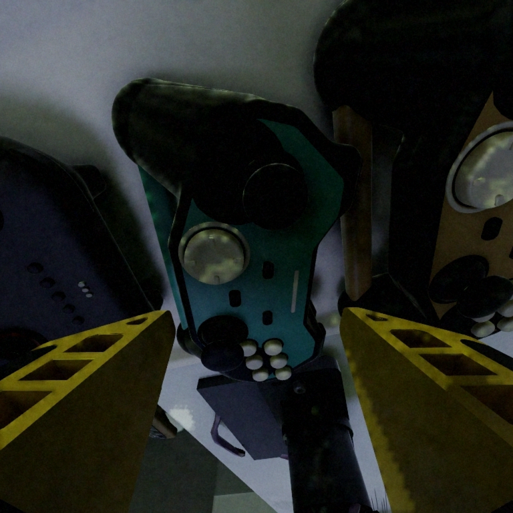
To center the gripper on the point at (x=282, y=481), go left or right?
(1) left (2) right
Answer:
2
To center the gripper on the point at (x=59, y=311), go left or right?
(1) left (2) right
Answer:
1
How much must you move, and which ways, to put your fingers on the point at (x=248, y=51)?
(1) left by 3 mm, then down by 97 mm, then forward by 49 mm (2) left by 3 mm, then up by 97 mm, then forward by 49 mm
Answer:
2
In the direction the fingers point, how far is the point at (x=59, y=311) ahead of the jaws (mm)?
Answer:
6 mm
What advance is still needed to bring the fingertips level with the point at (x=282, y=481)?
(1) 20 mm (2) 36 mm (3) 64 mm
Answer:
3
